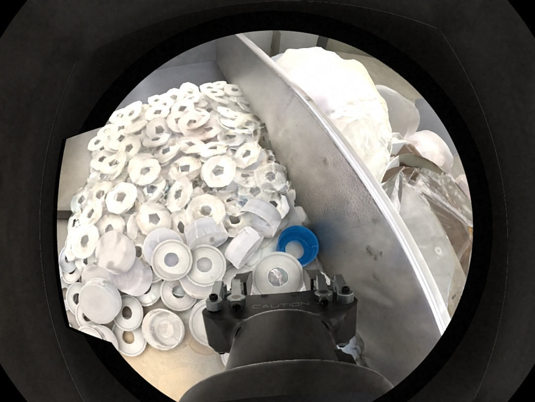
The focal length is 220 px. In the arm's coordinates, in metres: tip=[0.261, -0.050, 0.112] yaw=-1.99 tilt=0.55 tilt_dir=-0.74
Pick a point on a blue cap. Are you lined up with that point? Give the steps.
Blue cap: at (308, 236)
Spot straight below the gripper: (269, 282)
Offset right in the picture: about 0.062 m
Offset up in the picture: about 0.067 m
Picture right, in the arm's axes = (cos(yaw), sin(yaw)) = (cos(-1.99), sin(-1.99)) = (-0.407, -0.913)
Picture up, in the arm's axes = (-sin(yaw), cos(yaw)) = (0.913, -0.407)
Move = offset right * picture right + offset up * picture up = 0.062 * (-0.407, -0.913) + 0.067 * (0.913, -0.407) = (0.036, -0.084) m
New position = tip + move = (0.261, -0.050) + (0.036, -0.084) = (0.297, -0.134) m
Distance to move = sqrt(0.036^2 + (-0.084)^2) = 0.091 m
Lined up (within 0.02 m)? 0.091 >= 0.02, so no
